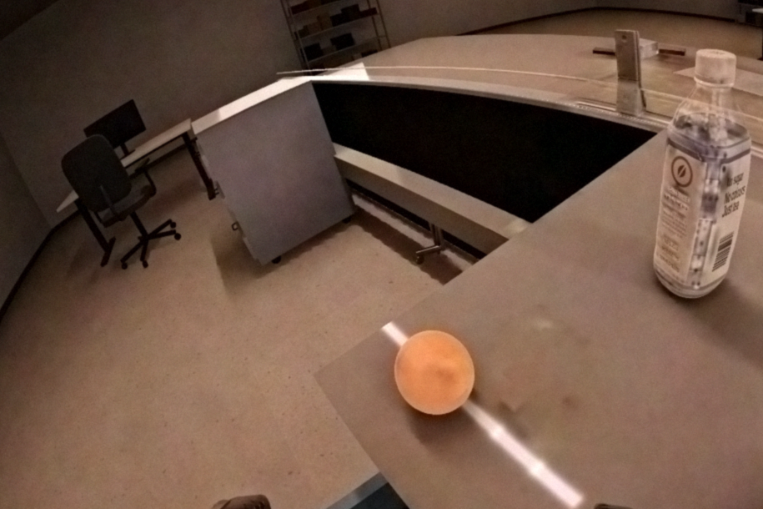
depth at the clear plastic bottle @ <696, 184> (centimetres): 23.8
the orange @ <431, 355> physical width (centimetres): 5.5
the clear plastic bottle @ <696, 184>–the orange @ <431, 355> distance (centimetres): 21.4
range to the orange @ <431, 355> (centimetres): 25.1
